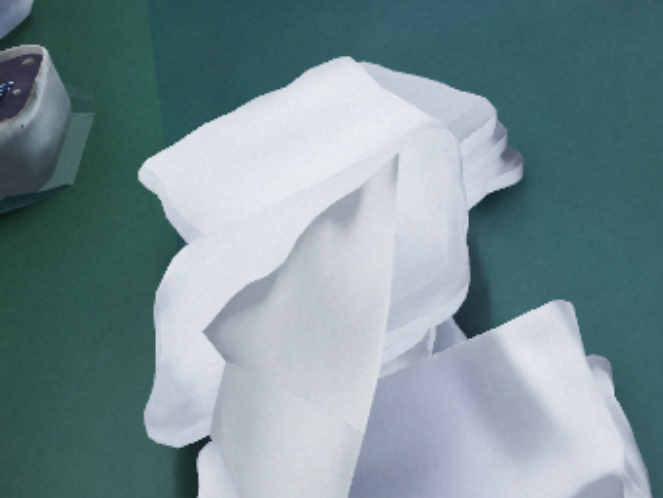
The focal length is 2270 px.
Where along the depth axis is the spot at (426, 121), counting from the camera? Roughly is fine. The depth is 85cm.
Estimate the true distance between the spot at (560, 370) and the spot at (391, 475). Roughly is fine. My estimate is 6cm.
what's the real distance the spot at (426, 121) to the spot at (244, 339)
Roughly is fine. Just about 17cm.
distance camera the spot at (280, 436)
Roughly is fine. It's about 68cm away.
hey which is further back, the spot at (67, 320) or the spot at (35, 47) The spot at (35, 47) is farther.
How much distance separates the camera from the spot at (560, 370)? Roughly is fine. Roughly 69cm.
